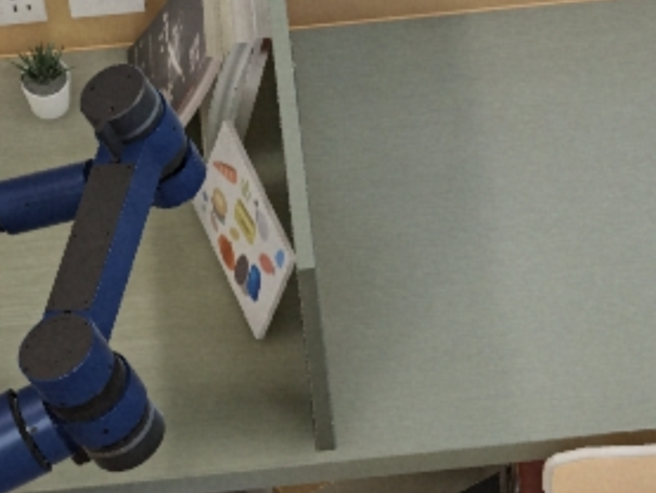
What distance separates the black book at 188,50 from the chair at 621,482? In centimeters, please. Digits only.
71
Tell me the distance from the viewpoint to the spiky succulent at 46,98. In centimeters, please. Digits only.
451
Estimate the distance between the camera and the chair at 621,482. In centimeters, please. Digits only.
428
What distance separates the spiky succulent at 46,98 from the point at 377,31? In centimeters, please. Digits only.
41
